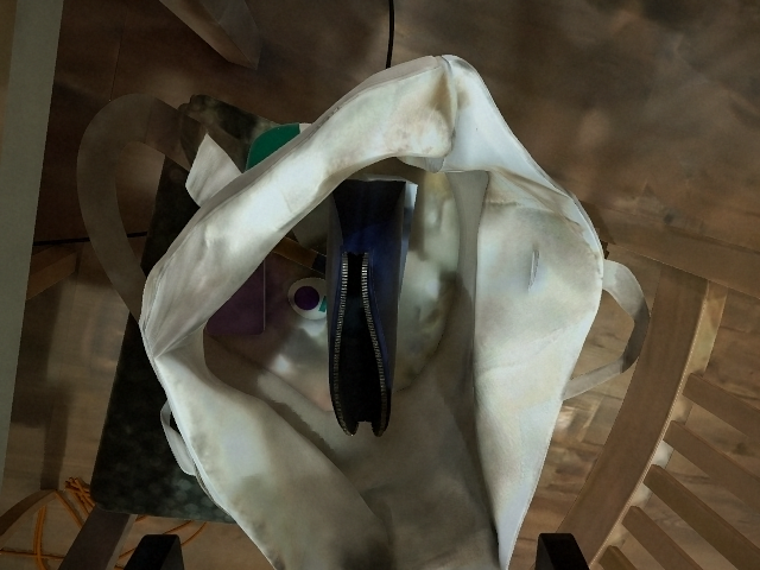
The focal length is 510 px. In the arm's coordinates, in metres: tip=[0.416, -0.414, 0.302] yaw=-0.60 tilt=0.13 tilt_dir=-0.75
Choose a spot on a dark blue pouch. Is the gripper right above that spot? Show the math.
Dark blue pouch: pixel (352, 235)
Going straight down, the gripper lands at: (329, 270)
Gap right in the picture ~ 0.013 m
Gap up in the picture ~ 0.032 m
Picture right, in the arm's axes = (cos(yaw), sin(yaw)) = (cos(-0.60), sin(-0.60)) = (0.825, -0.565)
Picture up, in the arm's axes = (-sin(yaw), cos(yaw)) = (0.565, 0.825)
Move = gap right * picture right + gap up * picture up = 0.013 * (0.825, -0.565) + 0.032 * (0.565, 0.825) = (0.029, 0.019) m
New position = tip + move = (0.416, -0.414) + (0.029, 0.019) = (0.445, -0.395) m
Distance to move = sqrt(0.029**2 + 0.019**2) = 0.035 m
Lined up (within 0.02 m)? 0.035 >= 0.02, so no
